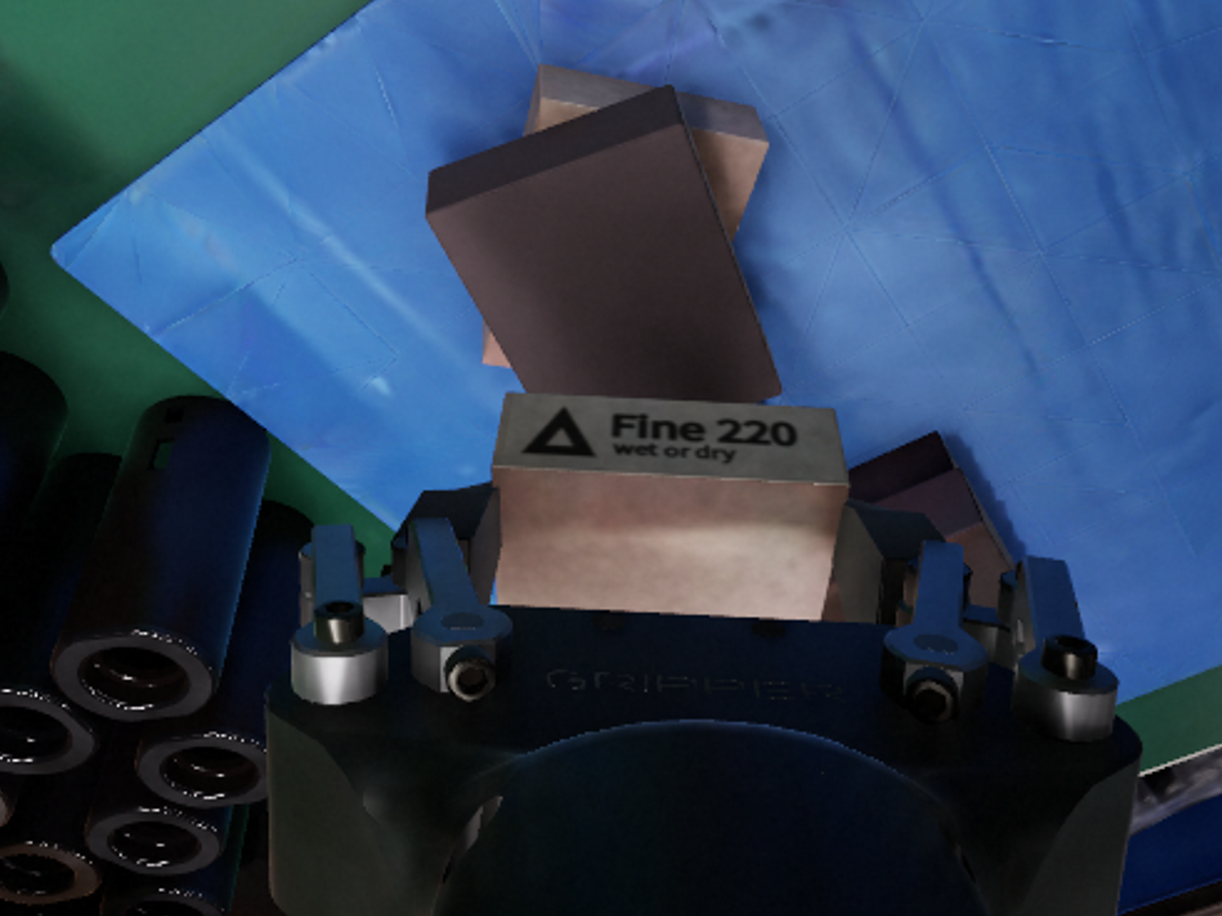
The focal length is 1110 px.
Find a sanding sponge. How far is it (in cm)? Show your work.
Position in the image: (573, 220)
Endpoints: (488, 325), (729, 237)
Span in the image = √((729 − 488)² + (325 − 237)²) = 257 px
Physical span ≈ 7.3 cm
Depth = focal length × physical span / span in the image = 1110 × 7.3 / 257 = 31.5 cm
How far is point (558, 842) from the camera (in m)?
0.080
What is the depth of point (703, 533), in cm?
21.4
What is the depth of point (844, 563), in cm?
20.2
